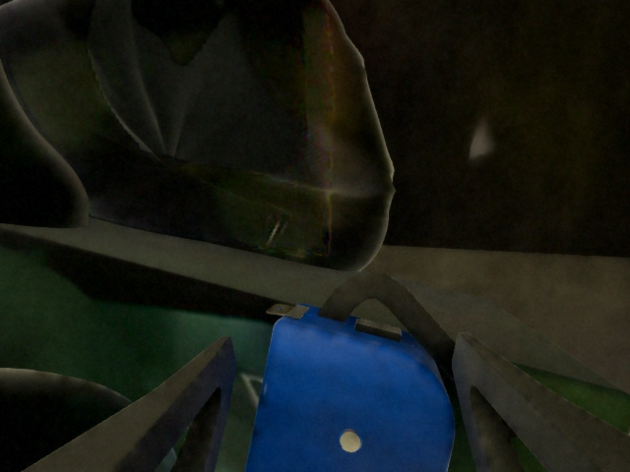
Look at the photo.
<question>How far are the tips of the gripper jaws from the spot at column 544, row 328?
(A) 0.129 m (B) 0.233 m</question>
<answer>(B)</answer>
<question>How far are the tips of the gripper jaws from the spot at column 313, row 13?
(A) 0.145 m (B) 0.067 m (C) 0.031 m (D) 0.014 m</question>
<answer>(A)</answer>
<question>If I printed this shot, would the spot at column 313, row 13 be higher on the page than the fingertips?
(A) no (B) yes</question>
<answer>(B)</answer>
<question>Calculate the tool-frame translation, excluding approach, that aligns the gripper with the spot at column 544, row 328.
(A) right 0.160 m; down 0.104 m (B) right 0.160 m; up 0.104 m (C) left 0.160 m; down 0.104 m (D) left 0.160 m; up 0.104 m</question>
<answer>(A)</answer>
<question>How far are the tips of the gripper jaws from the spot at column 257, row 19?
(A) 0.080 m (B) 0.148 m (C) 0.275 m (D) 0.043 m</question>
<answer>(B)</answer>
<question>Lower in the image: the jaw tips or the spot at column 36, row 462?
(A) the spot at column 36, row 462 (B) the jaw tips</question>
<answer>(A)</answer>
